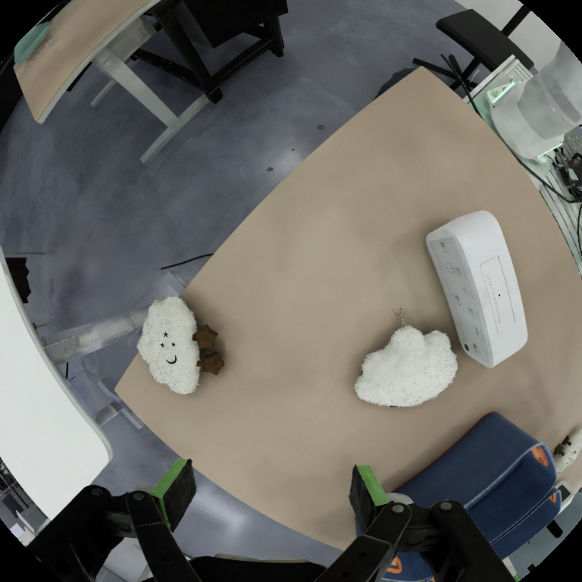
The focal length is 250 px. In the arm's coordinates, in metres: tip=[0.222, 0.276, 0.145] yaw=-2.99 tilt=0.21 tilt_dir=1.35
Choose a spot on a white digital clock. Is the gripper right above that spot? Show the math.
White digital clock: pixel (464, 280)
Going straight down, the gripper lands at: (290, 379)
Offset right in the image ≈ 0.148 m
Offset up in the image ≈ 0.104 m
Image right, in the arm's axes = (cos(yaw), sin(yaw)) = (cos(-2.99), sin(-2.99)) = (-0.989, -0.151)
Image up, in the arm's axes = (-sin(yaw), cos(yaw)) = (0.151, -0.989)
Move = offset right × image right + offset up × image up = 0.148 × (-0.989, -0.151) + 0.104 × (0.151, -0.989) = (-0.131, -0.125) m
Goal = tip + move = (0.222, 0.276) + (-0.131, -0.125) = (0.091, 0.151) m
Length of the move = √((-0.131)² + (-0.125)²) = 0.181 m
Lined up (within 0.02 m)? 0.181 ≥ 0.02, so no
